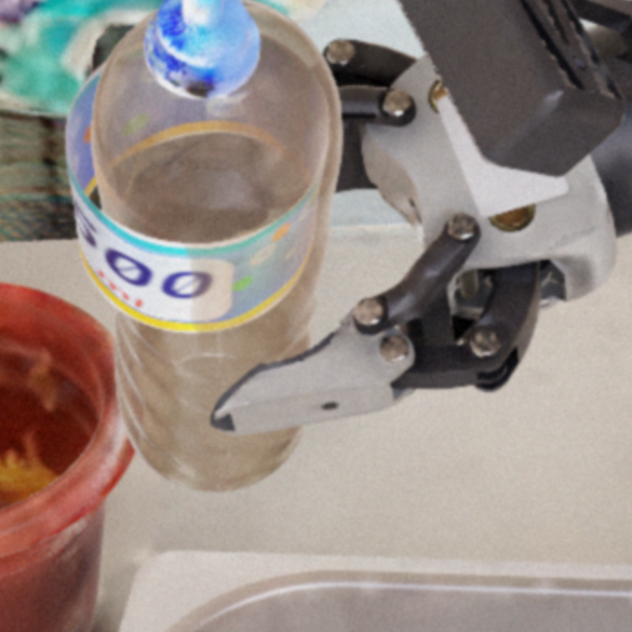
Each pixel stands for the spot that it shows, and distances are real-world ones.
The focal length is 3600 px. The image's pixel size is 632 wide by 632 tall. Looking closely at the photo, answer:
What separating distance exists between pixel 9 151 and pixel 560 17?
0.78 m

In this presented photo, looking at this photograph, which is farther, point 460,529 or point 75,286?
point 75,286

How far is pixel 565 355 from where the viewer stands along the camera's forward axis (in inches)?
49.20

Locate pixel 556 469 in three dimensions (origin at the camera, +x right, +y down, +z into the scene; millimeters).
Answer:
(80, 51, 1203)

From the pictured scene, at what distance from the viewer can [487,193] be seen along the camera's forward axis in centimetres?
96.8

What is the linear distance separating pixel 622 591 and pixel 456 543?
0.519 feet

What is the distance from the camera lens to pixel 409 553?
1178 mm

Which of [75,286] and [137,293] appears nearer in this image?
[137,293]

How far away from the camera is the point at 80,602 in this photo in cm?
113.5

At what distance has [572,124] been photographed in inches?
34.34

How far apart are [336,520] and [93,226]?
304mm

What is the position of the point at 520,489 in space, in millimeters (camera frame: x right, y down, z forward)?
(68, 58, 1197)

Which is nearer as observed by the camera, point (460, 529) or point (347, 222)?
point (460, 529)

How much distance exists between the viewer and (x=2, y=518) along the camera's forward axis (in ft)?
3.51

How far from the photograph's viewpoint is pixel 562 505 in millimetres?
1188

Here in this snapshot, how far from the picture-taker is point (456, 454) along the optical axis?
121.4cm

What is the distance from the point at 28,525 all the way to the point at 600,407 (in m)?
0.24
